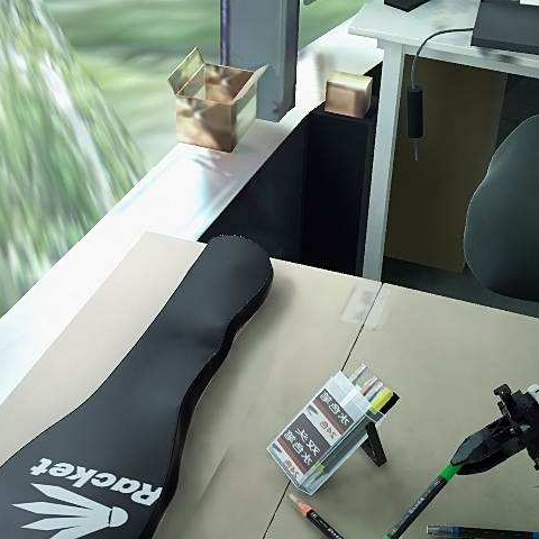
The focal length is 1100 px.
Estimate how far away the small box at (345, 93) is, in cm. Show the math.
Actual span ~ 10.8 cm
Endpoints: (325, 89), (370, 98)
Span in the image = sqrt((370 - 325)**2 + (98 - 89)**2) = 46 px
Depth = focal length * actual span / span in the image = 1100 * 10.8 / 46 = 258.3 cm
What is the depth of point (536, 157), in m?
2.021
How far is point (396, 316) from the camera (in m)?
1.577
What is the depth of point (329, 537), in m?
1.248
